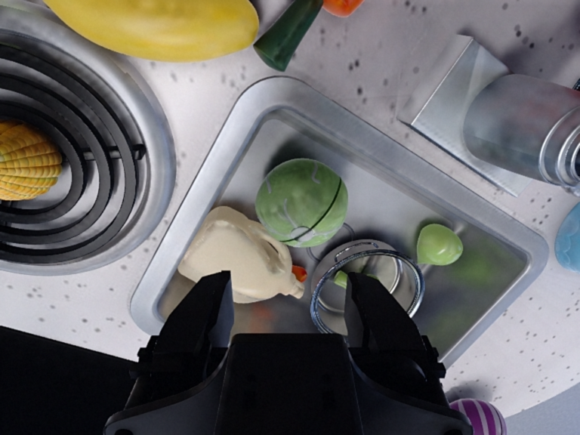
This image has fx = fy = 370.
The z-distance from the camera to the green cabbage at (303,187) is 9 in.
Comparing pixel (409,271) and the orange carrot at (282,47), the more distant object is pixel (409,271).
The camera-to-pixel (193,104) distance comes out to 7 in.
